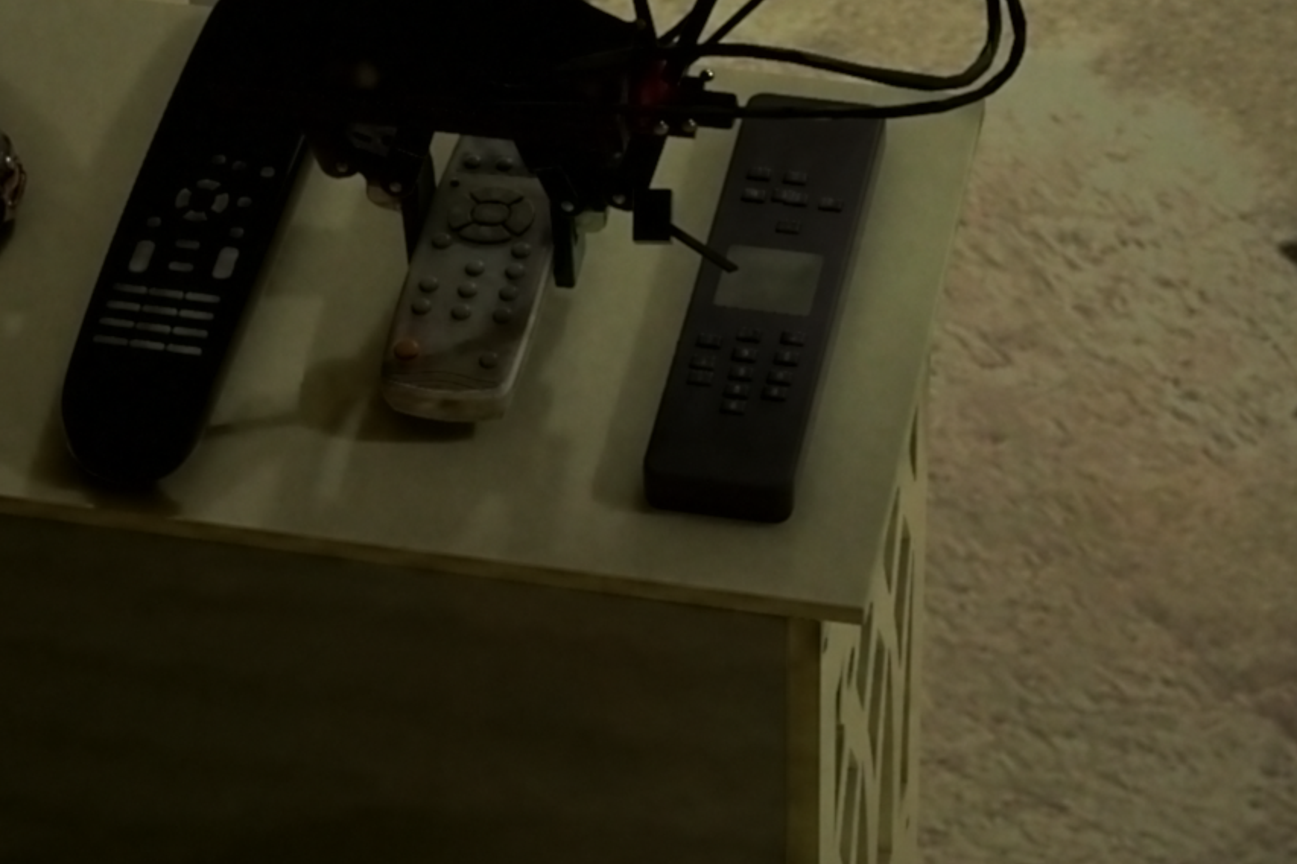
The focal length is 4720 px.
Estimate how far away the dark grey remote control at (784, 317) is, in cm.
162.4
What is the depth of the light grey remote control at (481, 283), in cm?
165.2
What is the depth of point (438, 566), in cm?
155.0
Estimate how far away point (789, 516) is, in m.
1.551
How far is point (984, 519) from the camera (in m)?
2.584
